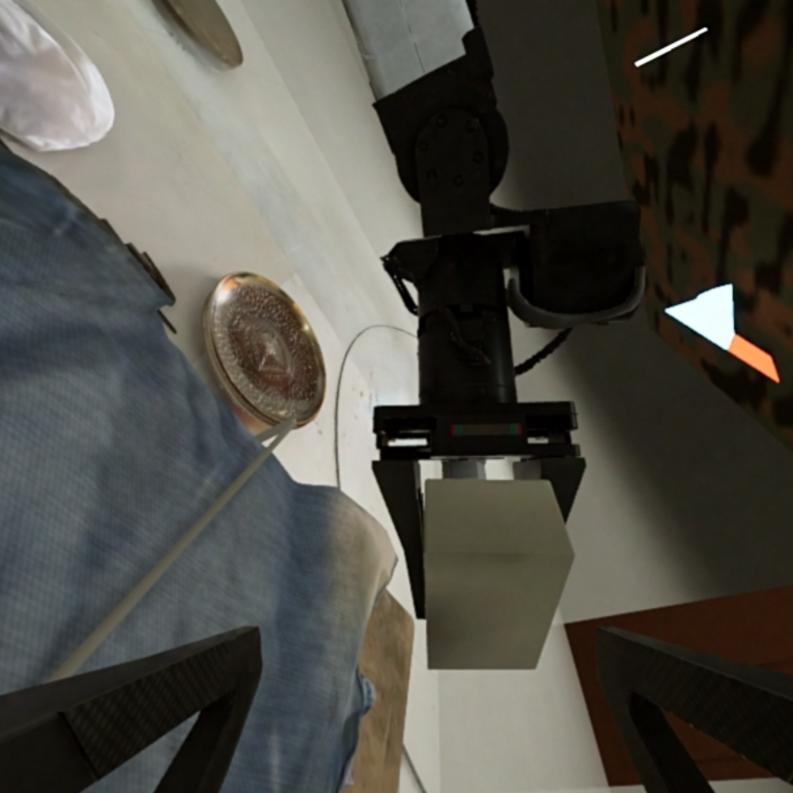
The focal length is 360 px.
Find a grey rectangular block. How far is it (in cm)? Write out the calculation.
Pixel: (506, 578)
Edges: (424, 574), (568, 574)
Size in pixels = 568 - 424 = 144 px
True size ≈ 5.1 cm
Distance from the camera = focal length × true size / size in pixels = 360 × 5.1 / 144 = 12.7 cm
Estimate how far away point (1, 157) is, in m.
0.20
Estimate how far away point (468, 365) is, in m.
0.19
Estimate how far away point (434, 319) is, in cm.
20.5
